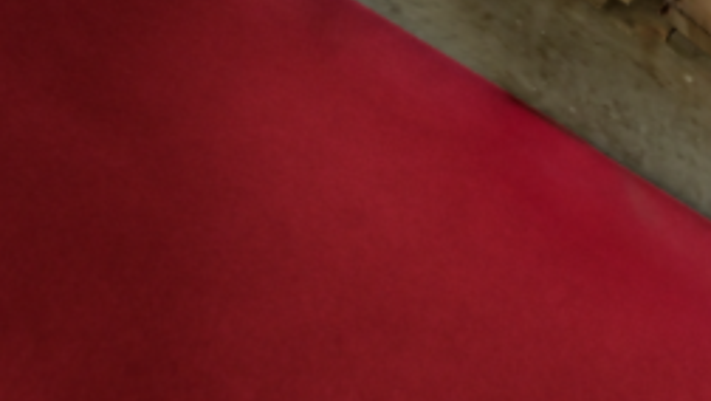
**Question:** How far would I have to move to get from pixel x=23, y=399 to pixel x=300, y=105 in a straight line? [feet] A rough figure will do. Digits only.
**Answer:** 1

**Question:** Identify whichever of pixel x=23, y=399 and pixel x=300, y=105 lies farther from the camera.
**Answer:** pixel x=300, y=105

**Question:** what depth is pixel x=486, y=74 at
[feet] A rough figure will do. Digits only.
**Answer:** 4

